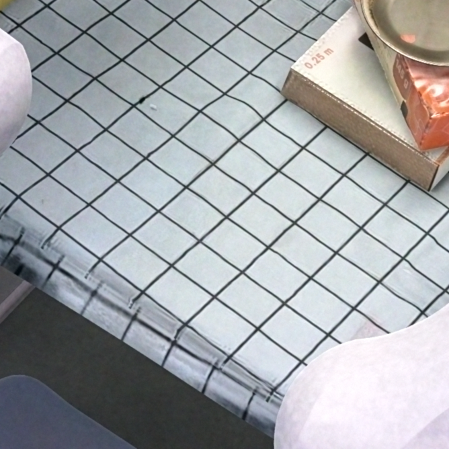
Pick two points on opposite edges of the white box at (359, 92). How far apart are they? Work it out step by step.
Physical size ≈ 17.4 cm
Edges: (312, 45), (443, 176)
Size in the image = √((443 - 312)² + (176 - 45)²) = 185 px
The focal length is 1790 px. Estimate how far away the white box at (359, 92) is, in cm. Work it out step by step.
Distance from the camera = focal length · physical size / size in the image = 1790 · 17.4 / 185 = 168.4 cm
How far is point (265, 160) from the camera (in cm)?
161.4
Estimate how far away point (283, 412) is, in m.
1.017
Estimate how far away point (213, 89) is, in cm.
165.9
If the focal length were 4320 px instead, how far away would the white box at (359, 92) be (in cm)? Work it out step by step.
Distance from the camera = focal length · physical size / size in the image = 4320 · 17.4 / 185 = 406.3 cm
